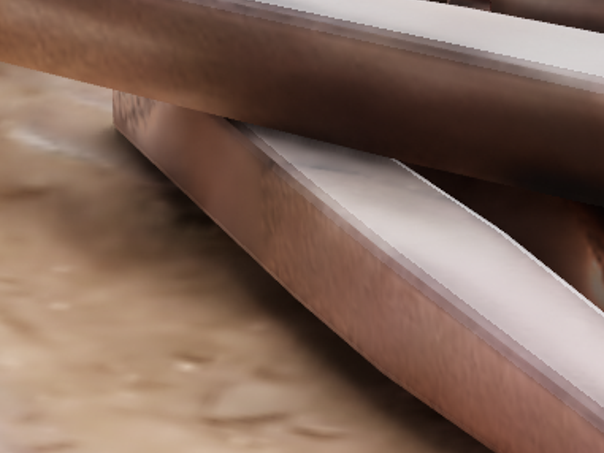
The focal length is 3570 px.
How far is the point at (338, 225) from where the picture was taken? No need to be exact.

0.48 m

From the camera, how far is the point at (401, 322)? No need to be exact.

0.47 m

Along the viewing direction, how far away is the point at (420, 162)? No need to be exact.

0.50 m

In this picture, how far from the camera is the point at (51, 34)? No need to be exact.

0.53 m

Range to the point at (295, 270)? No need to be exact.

0.50 m

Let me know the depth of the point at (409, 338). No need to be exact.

0.47 m

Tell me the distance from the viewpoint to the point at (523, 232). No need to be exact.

0.51 m

